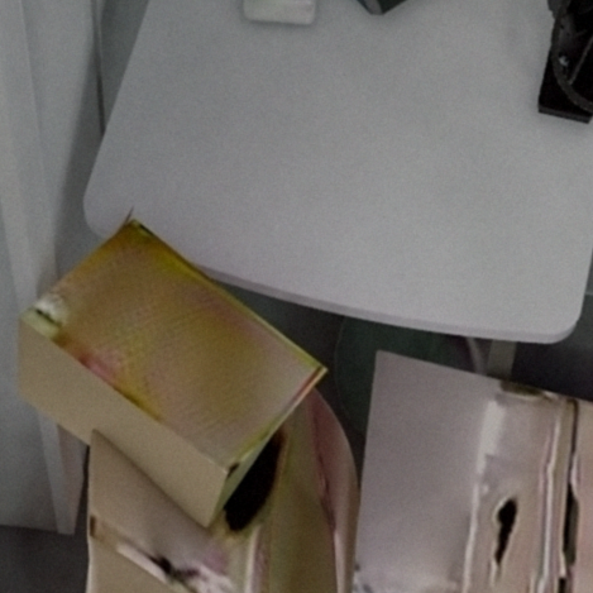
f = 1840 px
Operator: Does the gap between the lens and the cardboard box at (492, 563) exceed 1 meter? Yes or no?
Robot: Yes
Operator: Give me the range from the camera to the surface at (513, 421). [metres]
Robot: Roughly 2.36 meters.
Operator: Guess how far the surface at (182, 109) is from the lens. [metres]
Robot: Somewhere near 2.24 meters.
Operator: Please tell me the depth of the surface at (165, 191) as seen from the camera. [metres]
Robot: Its depth is about 2.18 meters.
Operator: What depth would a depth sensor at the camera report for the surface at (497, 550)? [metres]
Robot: Roughly 2.27 meters.
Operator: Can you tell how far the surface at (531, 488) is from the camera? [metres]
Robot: Close to 2.32 meters.
